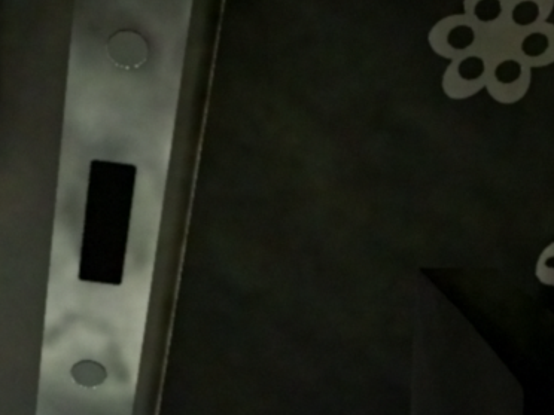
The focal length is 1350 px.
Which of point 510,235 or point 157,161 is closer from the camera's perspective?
point 157,161

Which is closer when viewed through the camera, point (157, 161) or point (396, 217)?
point (157, 161)

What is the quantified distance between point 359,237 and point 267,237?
0.54 inches

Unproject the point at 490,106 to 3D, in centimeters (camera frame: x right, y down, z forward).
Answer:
(3.0, -1.4, 19.2)

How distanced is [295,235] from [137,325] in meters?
0.062

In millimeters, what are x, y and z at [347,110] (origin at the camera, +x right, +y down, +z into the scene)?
(10, -14, 190)

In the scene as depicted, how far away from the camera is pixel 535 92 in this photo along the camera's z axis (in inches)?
7.53

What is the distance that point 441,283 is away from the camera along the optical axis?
11.5 centimetres

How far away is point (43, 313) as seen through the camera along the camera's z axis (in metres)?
0.142

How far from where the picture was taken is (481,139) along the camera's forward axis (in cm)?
19.5

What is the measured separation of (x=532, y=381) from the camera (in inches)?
3.44

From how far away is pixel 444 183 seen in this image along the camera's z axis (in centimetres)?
19.9

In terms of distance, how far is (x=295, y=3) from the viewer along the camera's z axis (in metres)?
0.180

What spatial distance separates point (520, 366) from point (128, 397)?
67 mm

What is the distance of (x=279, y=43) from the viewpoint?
7.20 inches

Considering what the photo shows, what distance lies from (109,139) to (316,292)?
8.4 centimetres

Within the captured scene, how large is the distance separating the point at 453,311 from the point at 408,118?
8.6 centimetres

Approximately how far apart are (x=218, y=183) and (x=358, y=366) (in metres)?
0.042

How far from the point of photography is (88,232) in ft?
0.445

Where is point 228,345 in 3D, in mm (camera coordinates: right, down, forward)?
(-8, 22, 213)
